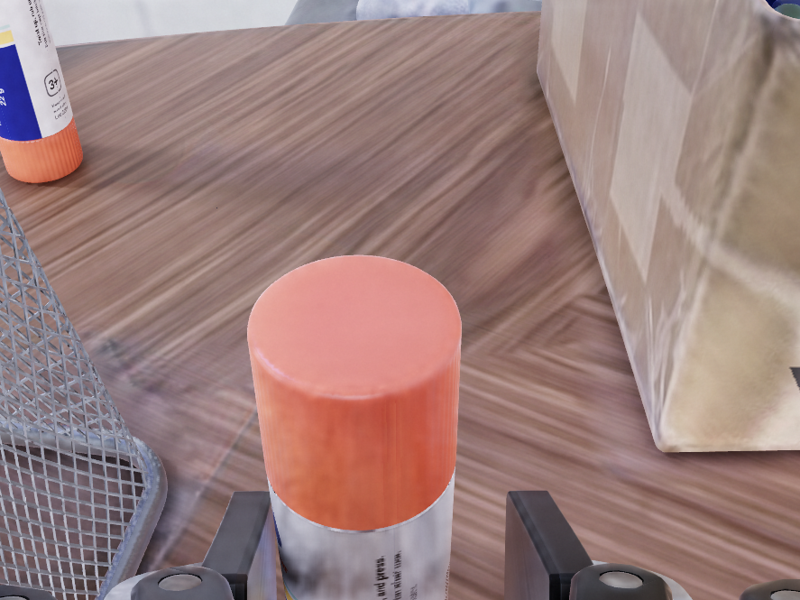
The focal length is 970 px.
Q1. left or right of the gripper, pixel 250,110? Tell me briefly.
A1. Left, judging by the image.

Q2. What's the left-right and up-down distance between where the gripper is pointing and pixel 455,192? Tell me briefly.
A2. Shift it 1 in to the right and 2 in up.

Q3. Say whether pixel 149,83 is less than 5 in from the pincer tips.
A3. No.

Q4. how far is pixel 250,110 in front of gripper along the direction its pointing
Tell me briefly.
A4. Pixel 250,110: 9 in.

Q5. Camera-to-pixel 455,192 range? Tell me briefly.
A5. Depth: 13 in.

Q6. To get pixel 250,110 straight ahead of the gripper, up or down in its camera view? Tell me briefly.
A6. Camera frame says up.

